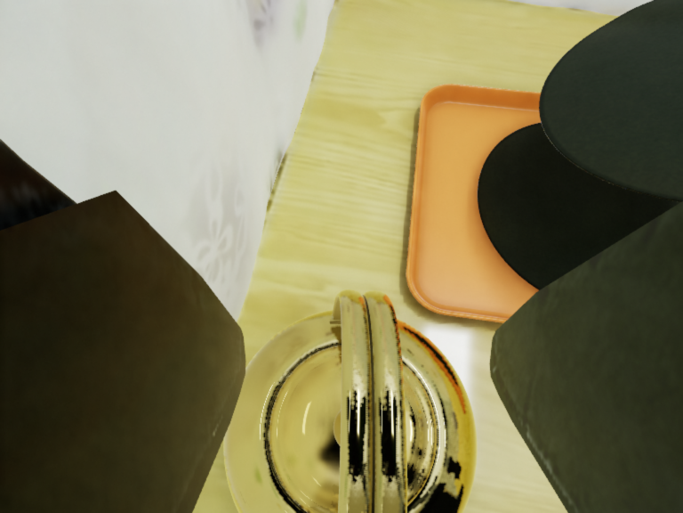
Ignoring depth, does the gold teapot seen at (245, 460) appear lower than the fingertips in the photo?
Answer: yes
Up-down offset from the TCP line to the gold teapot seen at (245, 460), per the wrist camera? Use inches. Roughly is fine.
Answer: 4in down
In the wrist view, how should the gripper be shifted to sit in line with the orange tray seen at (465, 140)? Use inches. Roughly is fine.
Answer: 4in to the right and 1in up
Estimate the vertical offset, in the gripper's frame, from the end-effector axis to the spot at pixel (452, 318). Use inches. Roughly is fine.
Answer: 4in down
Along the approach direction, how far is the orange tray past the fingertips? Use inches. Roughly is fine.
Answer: approximately 12in
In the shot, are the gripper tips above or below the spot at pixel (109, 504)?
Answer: above
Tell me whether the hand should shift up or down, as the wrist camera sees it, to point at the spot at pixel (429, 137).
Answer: up
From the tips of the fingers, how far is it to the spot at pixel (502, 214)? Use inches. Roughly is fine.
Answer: approximately 11in
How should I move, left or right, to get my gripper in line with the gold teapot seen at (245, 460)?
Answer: left
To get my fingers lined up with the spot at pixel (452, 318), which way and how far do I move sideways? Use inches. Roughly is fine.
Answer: 3in to the right
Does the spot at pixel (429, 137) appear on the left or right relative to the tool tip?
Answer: right
